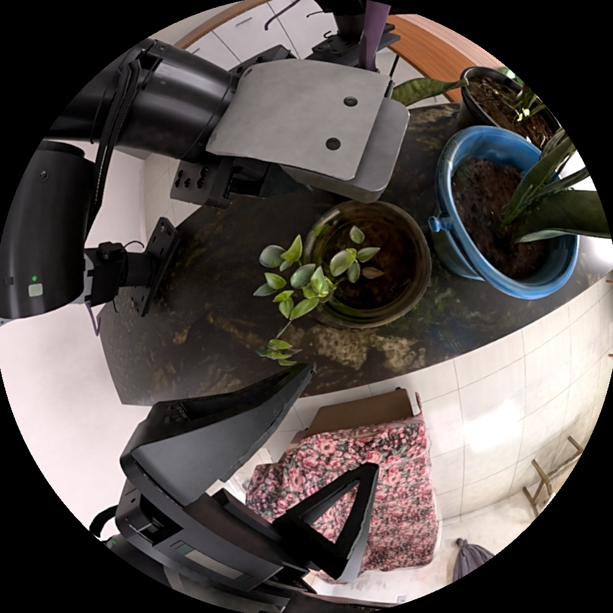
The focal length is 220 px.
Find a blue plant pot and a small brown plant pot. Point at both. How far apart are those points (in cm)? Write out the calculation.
Blue plant pot: pixel (531, 245), depth ~ 10.6 cm
Small brown plant pot: pixel (349, 268), depth ~ 17.3 cm
Difference across the image ~ 15.9 cm
Depth difference = 17.3 - 10.6 = 6.7 cm
Total distance = sqrt(difference across the image**2 + depth difference**2) = sqrt(15.9**2 + 6.7**2) = 17.3 cm
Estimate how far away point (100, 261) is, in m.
0.196
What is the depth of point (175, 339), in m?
0.359
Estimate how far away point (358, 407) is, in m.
1.076
